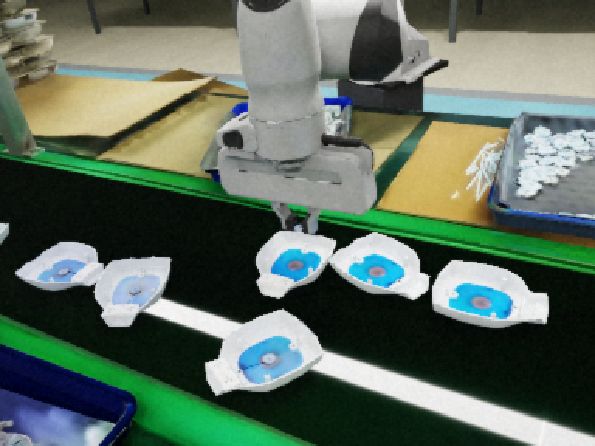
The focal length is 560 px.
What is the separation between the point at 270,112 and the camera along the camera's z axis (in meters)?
0.610

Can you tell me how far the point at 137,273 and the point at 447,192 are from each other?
1.508 ft

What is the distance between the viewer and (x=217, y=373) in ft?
1.856

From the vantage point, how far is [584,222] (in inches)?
27.38

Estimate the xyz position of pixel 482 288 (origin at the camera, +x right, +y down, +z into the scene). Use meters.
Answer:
(0.213, 0.076, 0.663)

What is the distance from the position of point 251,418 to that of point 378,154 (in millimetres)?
562

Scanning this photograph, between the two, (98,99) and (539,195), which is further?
(98,99)

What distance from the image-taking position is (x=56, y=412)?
1.727 ft

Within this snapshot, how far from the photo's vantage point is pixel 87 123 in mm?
1186

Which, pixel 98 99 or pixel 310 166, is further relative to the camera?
pixel 98 99

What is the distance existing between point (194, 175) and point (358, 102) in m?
0.499

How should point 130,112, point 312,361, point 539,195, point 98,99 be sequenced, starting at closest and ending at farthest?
point 312,361, point 539,195, point 130,112, point 98,99

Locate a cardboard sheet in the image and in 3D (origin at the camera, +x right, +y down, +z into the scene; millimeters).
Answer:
(422, 192), at (185, -45, 850)

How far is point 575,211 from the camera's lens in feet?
2.500

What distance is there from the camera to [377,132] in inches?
41.35

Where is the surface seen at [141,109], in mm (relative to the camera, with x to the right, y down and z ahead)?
(-328, -240, 1172)

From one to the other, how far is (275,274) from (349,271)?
0.094 meters

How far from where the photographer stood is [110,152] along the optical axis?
3.593ft
